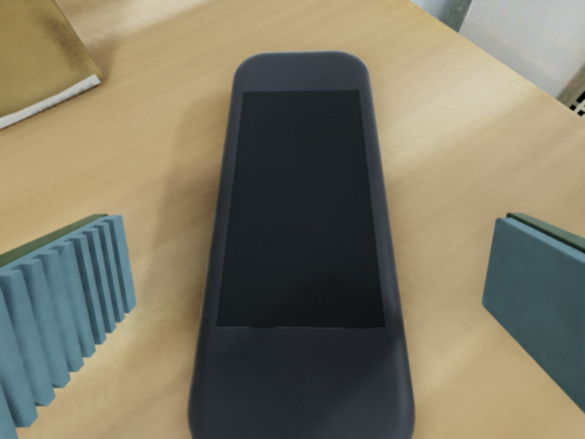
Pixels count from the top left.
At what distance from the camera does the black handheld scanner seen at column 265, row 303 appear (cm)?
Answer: 10.0 centimetres
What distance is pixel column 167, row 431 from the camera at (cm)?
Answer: 10.7 centimetres
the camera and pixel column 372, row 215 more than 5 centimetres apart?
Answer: yes
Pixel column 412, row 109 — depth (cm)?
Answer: 16.8 centimetres
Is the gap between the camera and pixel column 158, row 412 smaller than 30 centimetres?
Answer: yes
